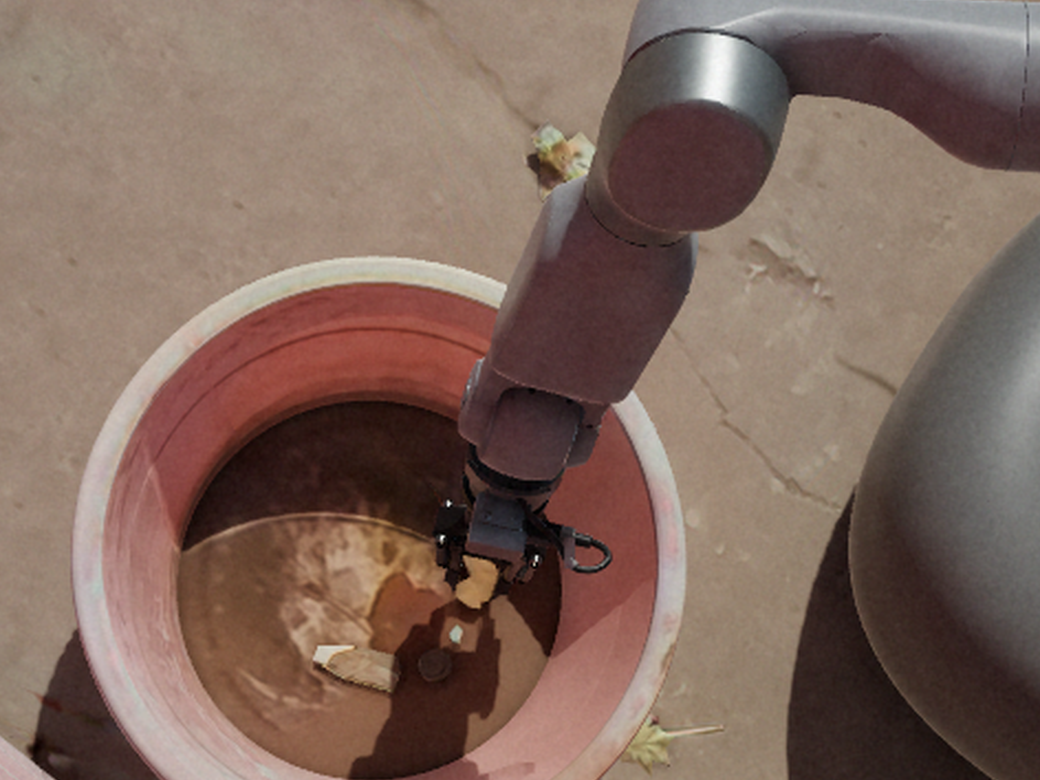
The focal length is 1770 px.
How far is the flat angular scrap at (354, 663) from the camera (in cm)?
150.2
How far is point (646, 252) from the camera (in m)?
1.043
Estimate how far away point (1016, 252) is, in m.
1.446
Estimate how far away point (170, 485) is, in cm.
147.6
